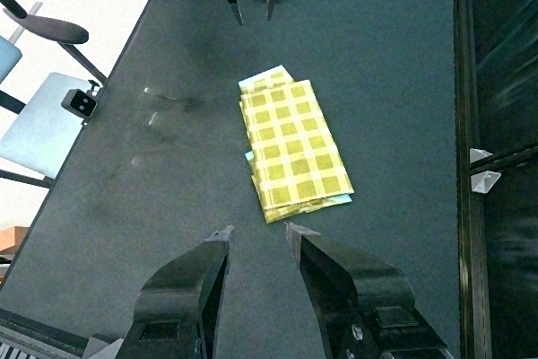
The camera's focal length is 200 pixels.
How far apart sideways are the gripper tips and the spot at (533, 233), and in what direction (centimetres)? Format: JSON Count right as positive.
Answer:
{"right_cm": 33.7}
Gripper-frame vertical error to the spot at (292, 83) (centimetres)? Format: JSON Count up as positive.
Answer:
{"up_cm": 11.0}
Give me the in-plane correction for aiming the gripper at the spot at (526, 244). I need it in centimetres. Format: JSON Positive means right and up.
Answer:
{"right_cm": 33.5, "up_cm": -8.2}
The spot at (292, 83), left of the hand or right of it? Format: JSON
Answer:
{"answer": "right"}
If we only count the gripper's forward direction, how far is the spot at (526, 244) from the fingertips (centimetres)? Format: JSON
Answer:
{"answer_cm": 6.7}
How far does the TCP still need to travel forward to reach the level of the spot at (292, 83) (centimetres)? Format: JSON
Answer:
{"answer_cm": 33.4}
